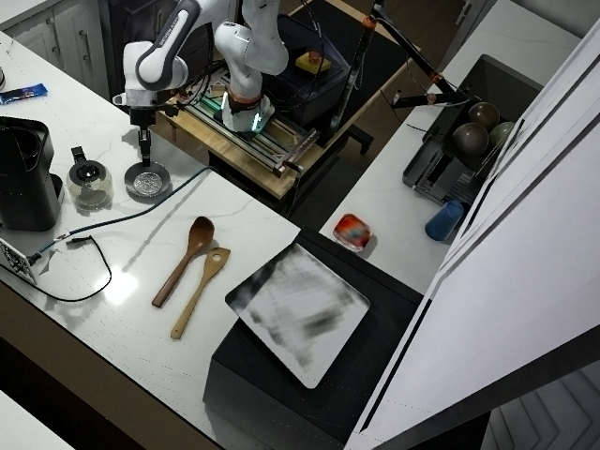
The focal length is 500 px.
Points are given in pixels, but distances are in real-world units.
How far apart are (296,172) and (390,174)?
0.37 m

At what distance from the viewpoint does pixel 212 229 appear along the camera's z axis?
1.42m

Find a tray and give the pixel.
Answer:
(291, 308)

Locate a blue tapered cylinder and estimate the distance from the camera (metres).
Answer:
(436,232), 1.608 metres

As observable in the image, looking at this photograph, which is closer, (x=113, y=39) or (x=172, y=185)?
(x=172, y=185)

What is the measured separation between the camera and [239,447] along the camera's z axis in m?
1.17

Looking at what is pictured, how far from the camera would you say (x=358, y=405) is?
0.94m

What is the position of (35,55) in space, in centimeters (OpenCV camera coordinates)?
(-89.9, -57.4, 169.8)

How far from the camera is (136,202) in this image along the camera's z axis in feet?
4.82

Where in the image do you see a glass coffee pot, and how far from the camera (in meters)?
[84, 174], 1.360 meters

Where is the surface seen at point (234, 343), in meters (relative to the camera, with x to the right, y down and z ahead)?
(-0.124, 0.226, 0.954)

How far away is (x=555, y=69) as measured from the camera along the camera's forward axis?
2.36 m

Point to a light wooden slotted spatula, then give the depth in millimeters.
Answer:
(215, 268), 1397 millimeters

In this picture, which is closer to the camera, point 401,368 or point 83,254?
point 401,368

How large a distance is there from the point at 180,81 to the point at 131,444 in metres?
1.40

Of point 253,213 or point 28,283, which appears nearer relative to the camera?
point 28,283

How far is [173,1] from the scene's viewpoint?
247.7cm

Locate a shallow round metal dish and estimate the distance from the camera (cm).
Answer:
(156,183), 151.5 cm

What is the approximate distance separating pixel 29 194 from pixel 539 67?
7.236ft

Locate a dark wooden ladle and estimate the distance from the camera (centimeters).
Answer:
(198,231), 143.1 centimeters

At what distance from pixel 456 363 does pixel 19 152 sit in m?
0.98

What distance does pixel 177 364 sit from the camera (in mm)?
1239

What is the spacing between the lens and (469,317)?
65.6 centimetres
